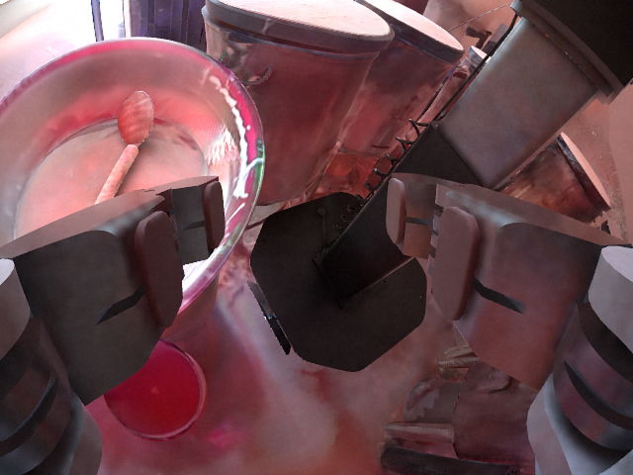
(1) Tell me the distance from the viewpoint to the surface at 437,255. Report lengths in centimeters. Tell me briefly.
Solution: The surface at 437,255 lies at roughly 7.8 centimeters from the camera.
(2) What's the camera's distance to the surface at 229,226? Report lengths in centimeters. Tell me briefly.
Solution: The surface at 229,226 has a depth from the camera of 31.6 centimeters.
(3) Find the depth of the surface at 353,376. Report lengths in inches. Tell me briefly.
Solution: Looking through the camera, the surface at 353,376 is about 35.5 inches away.
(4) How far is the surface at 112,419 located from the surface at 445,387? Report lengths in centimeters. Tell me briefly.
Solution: The surface at 112,419 and the surface at 445,387 are 116.2 centimeters apart.
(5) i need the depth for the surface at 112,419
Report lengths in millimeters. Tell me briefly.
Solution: The surface at 112,419 lies at roughly 573 millimeters from the camera.
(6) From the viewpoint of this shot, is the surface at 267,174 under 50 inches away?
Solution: Yes
